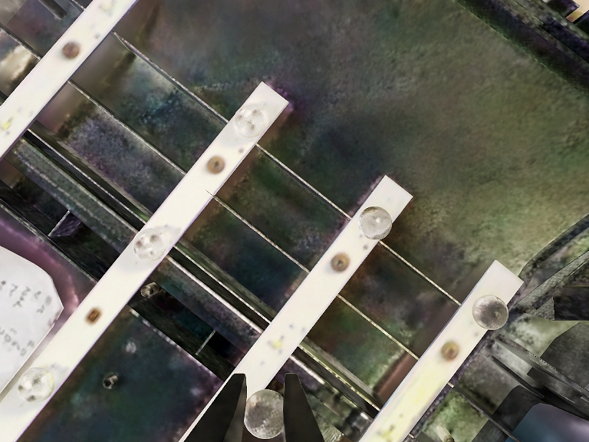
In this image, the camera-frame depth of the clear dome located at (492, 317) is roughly 114 millimetres.
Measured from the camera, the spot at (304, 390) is 123 millimetres away.
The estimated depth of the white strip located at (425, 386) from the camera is 119 millimetres.
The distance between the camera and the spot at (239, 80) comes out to 134 millimetres.
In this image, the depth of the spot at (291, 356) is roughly 122 millimetres.
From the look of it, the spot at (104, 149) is 138 millimetres from the camera.
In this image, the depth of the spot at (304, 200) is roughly 135 millimetres.
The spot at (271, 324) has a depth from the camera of 121 millimetres.
